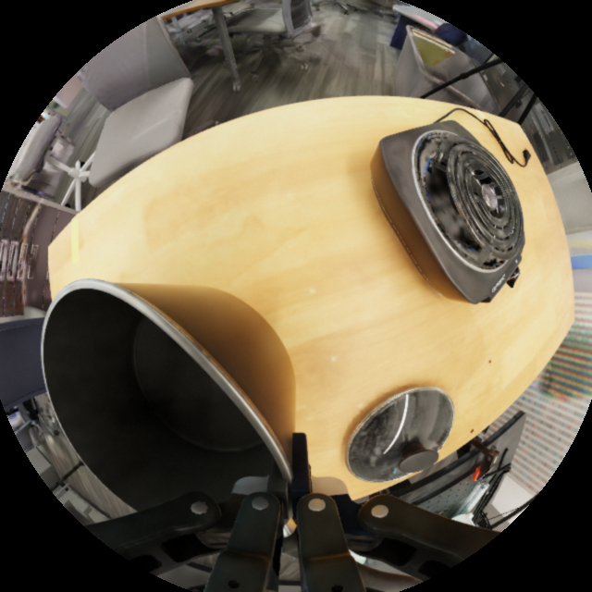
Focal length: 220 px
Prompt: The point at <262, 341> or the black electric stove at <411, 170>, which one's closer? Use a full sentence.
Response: Between the black electric stove at <411, 170> and the point at <262, 341>, the one that comes first in depth is the point at <262, 341>.

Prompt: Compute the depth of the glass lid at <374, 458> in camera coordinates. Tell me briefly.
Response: The glass lid at <374, 458> sits 8.0 inches from the camera.

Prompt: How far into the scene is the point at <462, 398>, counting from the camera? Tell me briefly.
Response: The point at <462, 398> sits 9.0 inches from the camera.

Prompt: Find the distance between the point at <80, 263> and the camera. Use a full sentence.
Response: The camera sees the point at <80, 263> at a depth of 8.4 inches.

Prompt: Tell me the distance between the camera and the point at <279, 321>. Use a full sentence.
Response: The distance between the lens and the point at <279, 321> is 8.7 inches.

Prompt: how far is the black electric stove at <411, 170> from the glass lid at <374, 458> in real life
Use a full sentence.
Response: Going straight from the glass lid at <374, 458> to the black electric stove at <411, 170> covers 12.6 inches.

